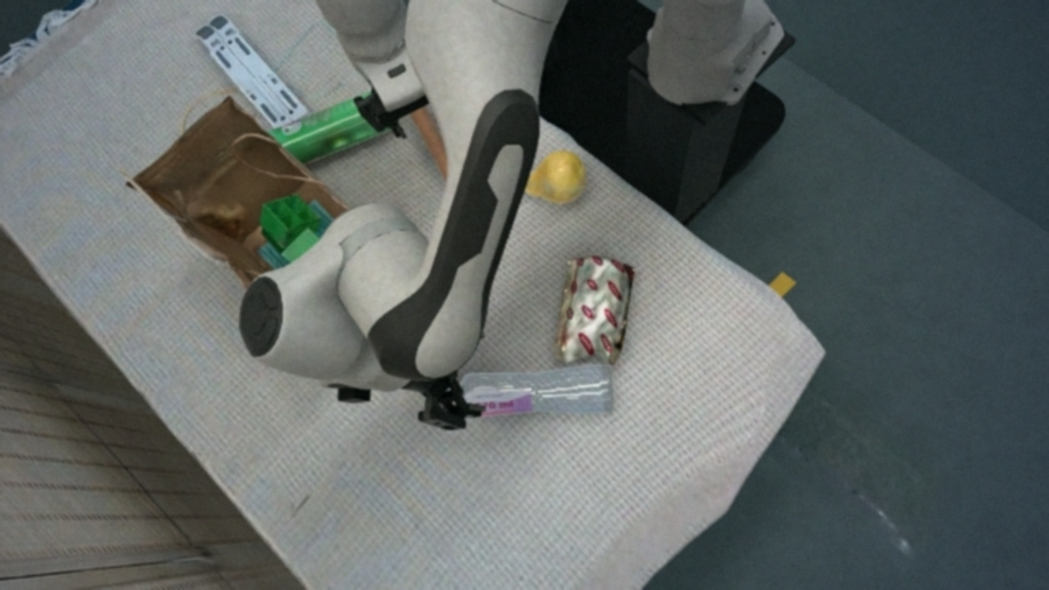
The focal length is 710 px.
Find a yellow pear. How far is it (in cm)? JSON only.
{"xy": [560, 183], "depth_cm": 102.9}
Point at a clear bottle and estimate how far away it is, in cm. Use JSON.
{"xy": [582, 389], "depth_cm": 94.0}
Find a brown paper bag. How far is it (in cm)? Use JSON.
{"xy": [235, 186], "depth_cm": 106.1}
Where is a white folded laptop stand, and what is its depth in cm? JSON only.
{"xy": [268, 78], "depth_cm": 120.9}
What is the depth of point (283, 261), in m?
1.117
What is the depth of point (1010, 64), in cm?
185.2
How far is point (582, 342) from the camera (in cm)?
99.4
